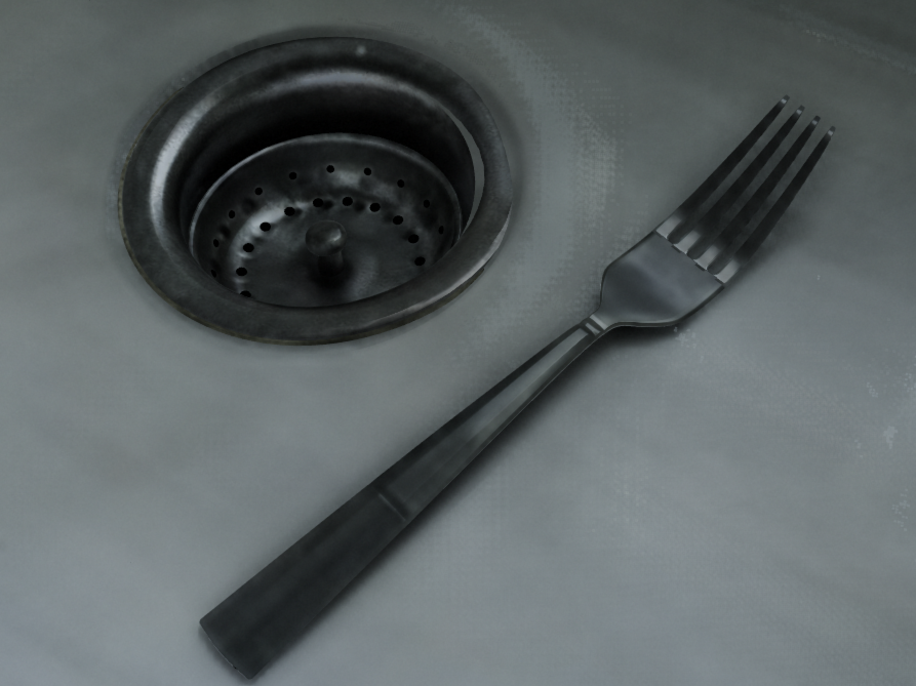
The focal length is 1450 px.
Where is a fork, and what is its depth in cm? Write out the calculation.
Location: (315, 560)
Edges: (228, 663), (800, 151)
Size in pixels = sqrt((800 - 228)^2 + (663 - 151)^2) = 768 px
True size: about 19.4 cm
Distance from the camera = focal length * true size / size in pixels = 1450 * 19.4 / 768 = 36.6 cm
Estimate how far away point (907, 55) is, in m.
0.414
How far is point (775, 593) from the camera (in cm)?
33.2
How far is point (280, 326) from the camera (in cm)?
38.4
